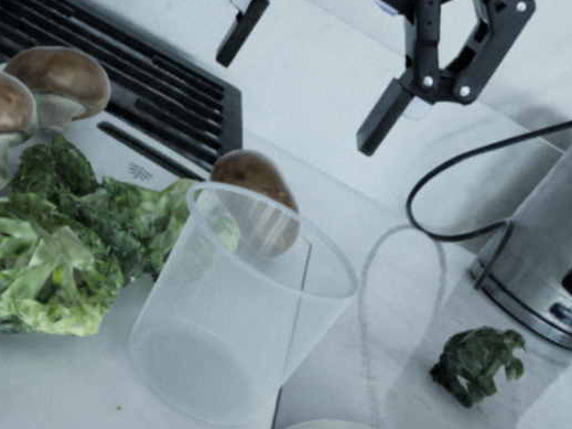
Q: Tell me if the spot at column 284, row 143 is farther away than the green vegetable @ column 45, row 292. Reply YES or NO.
A: YES.
Q: i need the depth for the clear plastic cup @ column 230, row 346
In centimetres, please.
A: Depth: 27.0cm.
Q: Check if the spot at column 464, row 0 is closer to camera than the spot at column 378, row 396. Reply YES or NO.
A: NO.
Q: quick q: the spot at column 30, row 29 under 140cm from the cam? Reply YES or NO.
A: YES.
Q: For this image, determine the depth of the spot at column 345, row 102. In centimetres, please.
A: I'd estimate 85.4cm.
